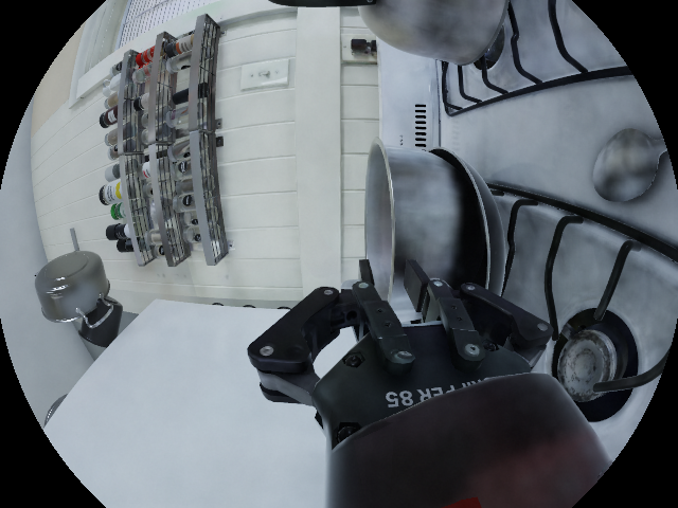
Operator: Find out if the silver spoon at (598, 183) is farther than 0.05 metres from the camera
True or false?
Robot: true
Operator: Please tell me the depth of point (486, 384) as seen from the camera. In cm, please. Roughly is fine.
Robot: 4 centimetres
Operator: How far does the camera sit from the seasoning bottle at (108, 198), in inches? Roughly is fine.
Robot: 17 inches
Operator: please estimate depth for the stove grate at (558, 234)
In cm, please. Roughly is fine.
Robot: 12 centimetres
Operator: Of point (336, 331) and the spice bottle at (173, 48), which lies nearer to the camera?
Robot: point (336, 331)
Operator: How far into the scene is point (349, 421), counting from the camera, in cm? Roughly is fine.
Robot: 5 centimetres
